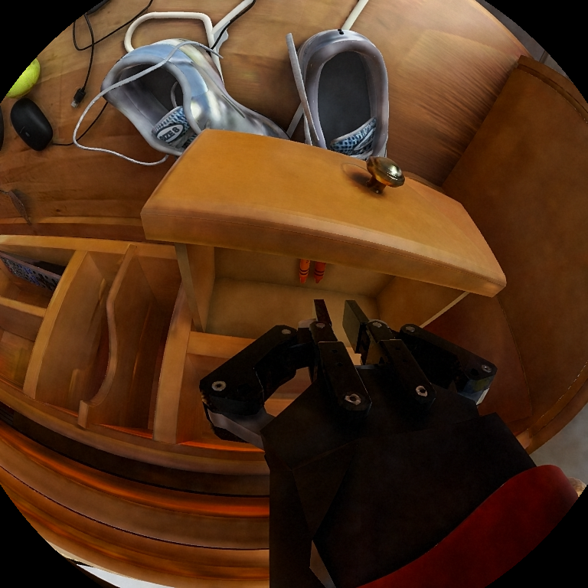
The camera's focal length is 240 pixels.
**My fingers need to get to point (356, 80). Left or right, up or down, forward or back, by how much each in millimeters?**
Right: 37 mm, up: 213 mm, forward: 78 mm.

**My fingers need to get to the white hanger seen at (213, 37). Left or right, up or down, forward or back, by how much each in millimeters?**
Left: 109 mm, up: 272 mm, forward: 70 mm.

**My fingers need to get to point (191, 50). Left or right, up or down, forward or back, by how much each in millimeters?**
Left: 126 mm, up: 246 mm, forward: 57 mm.

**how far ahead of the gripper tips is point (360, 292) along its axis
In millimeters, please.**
About 83 mm.

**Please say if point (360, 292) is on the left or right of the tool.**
Right.

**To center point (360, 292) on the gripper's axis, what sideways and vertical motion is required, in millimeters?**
Right: 48 mm, down: 17 mm.

